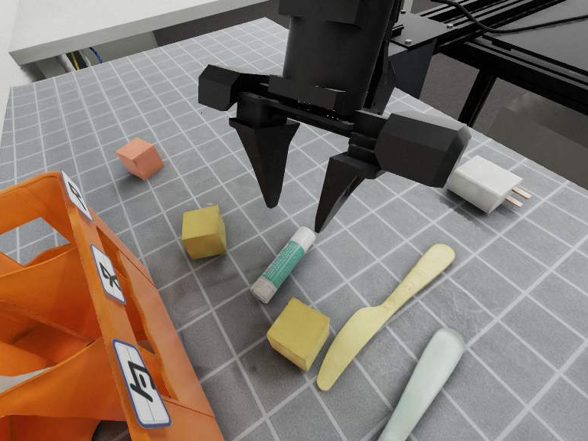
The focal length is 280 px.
sensor-to-white charger plug at pixel (494, 190) distance = 286 millimeters
camera range to the green spoon at pixel (416, 397) = 196 millimeters
the orange red cube at pixel (142, 155) depth (from camera) = 349 millimeters
the yellow knife at pixel (413, 284) minus the surface at (184, 384) depth = 78 millimeters
the yellow cube at pixel (298, 331) depth estimate = 204 millimeters
